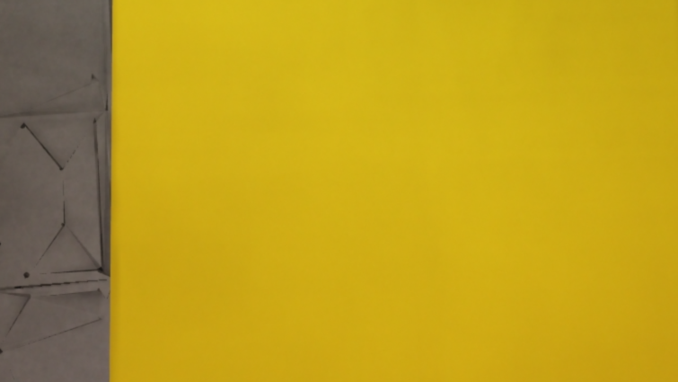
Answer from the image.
For the point at <92, 171> and the point at <364, 218>, whose distance to the camera is larger? Answer: the point at <92, 171>
From the camera's point of view, is the point at <515, 55> more than 100 millimetres away? Answer: yes
Can you tell me whether the point at <170, 192> or the point at <48, 197> is closer to the camera? Answer: the point at <170, 192>
Straight-line distance, the point at <170, 192> to the point at <92, 171> (mm)? Say it as you would aloud. Answer: six hundred thirty-three millimetres
The point at <173, 334> is how far from the camera (mm)? Say it as you would aloud. Answer: one hundred thirty-four millimetres
Measure the point at <515, 55> to the point at <364, 218>, straight line. Give it in mm. Say it as you would aloud. Answer: twenty-nine millimetres
Estimate the camera's range to the point at <502, 166>. Give it in mm. Say it as you would aloud. Answer: one hundred thirty-six millimetres
